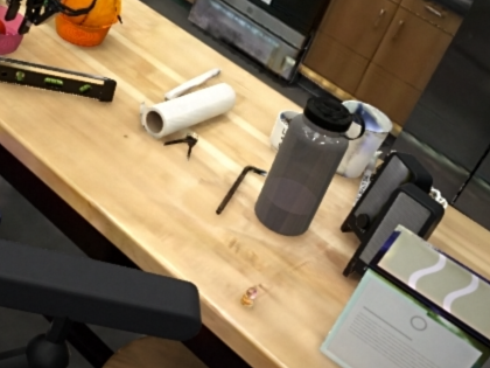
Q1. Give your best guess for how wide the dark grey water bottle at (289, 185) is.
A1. About 9.1 cm.

